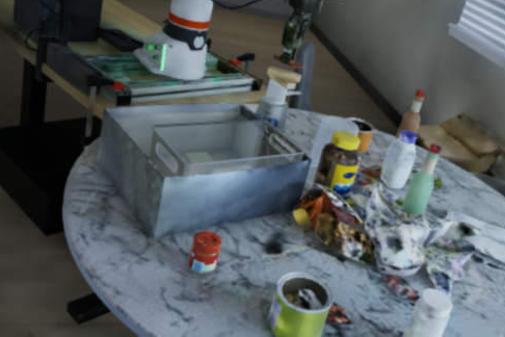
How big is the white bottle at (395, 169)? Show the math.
Actual size: about 11.6 cm
Endpoints: (390, 188), (405, 142)
Size in pixels = sqrt((405 - 390)^2 + (188 - 142)^2) = 48 px
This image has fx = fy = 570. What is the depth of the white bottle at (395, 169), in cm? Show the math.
Depth = focal length * actual size / size in pixels = 570 * 11.6 / 48 = 137.8 cm
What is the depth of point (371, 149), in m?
1.534
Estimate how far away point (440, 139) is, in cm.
305.2
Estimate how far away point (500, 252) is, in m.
1.180
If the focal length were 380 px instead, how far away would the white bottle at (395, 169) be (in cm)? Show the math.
Depth = focal length * actual size / size in pixels = 380 * 11.6 / 48 = 91.8 cm
